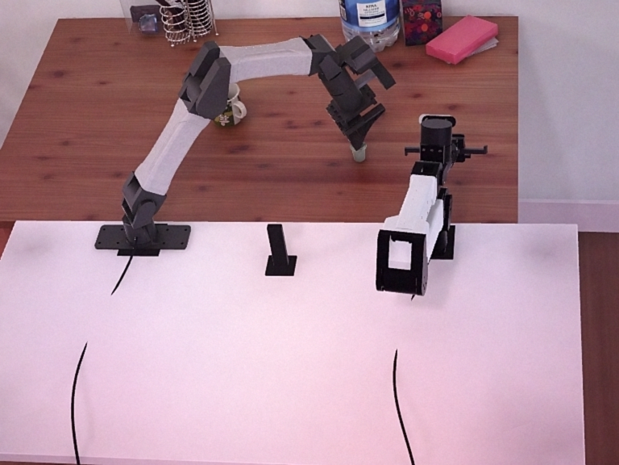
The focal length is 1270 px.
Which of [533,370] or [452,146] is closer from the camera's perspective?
[533,370]

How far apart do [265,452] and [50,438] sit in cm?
40.6

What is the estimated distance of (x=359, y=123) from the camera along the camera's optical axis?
8.711ft

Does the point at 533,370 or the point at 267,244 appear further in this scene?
the point at 267,244

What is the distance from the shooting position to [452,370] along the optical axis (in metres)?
2.33

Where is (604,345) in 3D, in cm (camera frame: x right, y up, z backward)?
(76.8, -29.5, -329.3)

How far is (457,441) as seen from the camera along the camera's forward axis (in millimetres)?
2219

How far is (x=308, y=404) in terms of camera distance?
2.31 meters

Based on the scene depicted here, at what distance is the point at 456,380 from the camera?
2.31m

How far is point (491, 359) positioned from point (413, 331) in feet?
0.53

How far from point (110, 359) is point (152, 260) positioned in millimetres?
267

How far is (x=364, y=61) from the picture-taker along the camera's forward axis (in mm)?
2593

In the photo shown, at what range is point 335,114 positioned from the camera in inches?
105.69

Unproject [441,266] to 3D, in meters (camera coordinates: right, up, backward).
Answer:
(0.262, -0.067, -2.521)

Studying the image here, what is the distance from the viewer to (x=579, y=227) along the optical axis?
11.753ft

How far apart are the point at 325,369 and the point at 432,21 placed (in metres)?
1.03

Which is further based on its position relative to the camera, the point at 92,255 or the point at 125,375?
the point at 92,255
